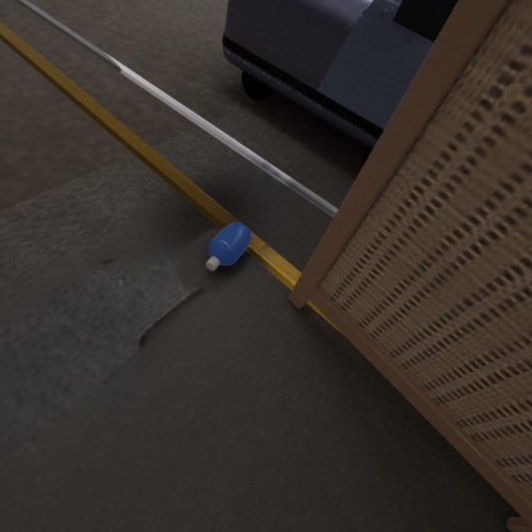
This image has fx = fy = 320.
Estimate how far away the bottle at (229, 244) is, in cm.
65.1
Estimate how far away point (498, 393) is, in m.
0.411
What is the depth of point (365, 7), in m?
0.720
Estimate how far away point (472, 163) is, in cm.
32.0
